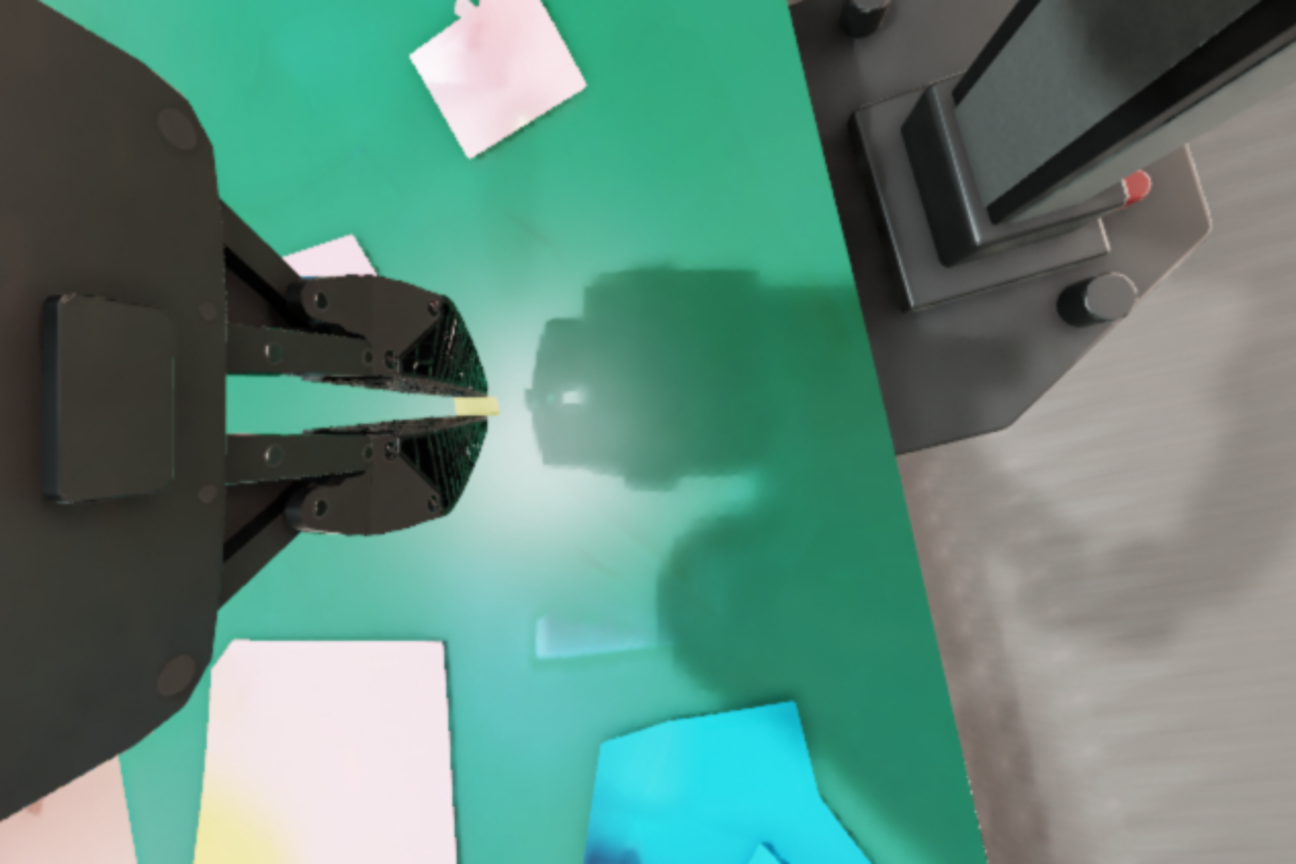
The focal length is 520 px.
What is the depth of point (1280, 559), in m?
0.821
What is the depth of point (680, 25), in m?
0.223
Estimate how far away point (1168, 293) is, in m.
0.843
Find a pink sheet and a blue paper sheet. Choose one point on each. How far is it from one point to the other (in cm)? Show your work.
Pink sheet: at (504, 50), depth ≈ 23.0 cm
Blue paper sheet: at (662, 832), depth ≈ 22.3 cm
Gap across the image ≈ 34.5 cm
Depth gap = 23.0 − 22.3 = 0.7 cm
Total distance = √(gap across the image² + depth gap²) = √(34.5² + 0.7²) = 34.5 cm
